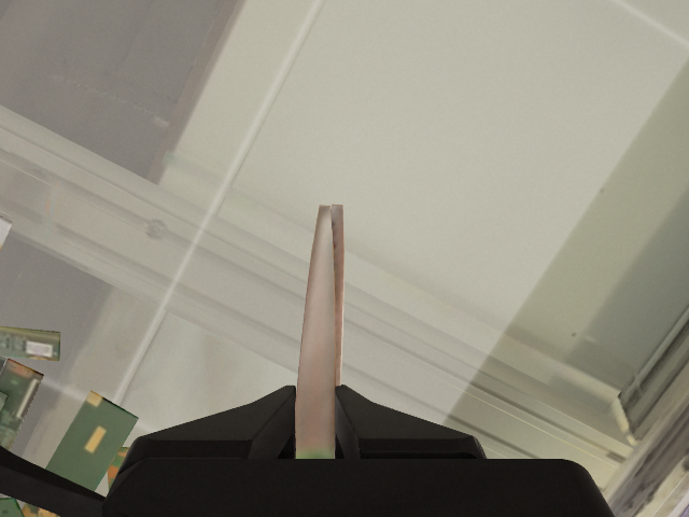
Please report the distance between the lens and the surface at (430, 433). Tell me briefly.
It's 11.4 cm away.
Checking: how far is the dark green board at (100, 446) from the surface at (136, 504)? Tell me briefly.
Approximately 39.6 cm.
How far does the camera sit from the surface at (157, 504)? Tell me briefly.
Somewhere near 9.7 cm.
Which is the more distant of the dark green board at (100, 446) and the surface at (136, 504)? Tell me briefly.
The dark green board at (100, 446), I'd say.
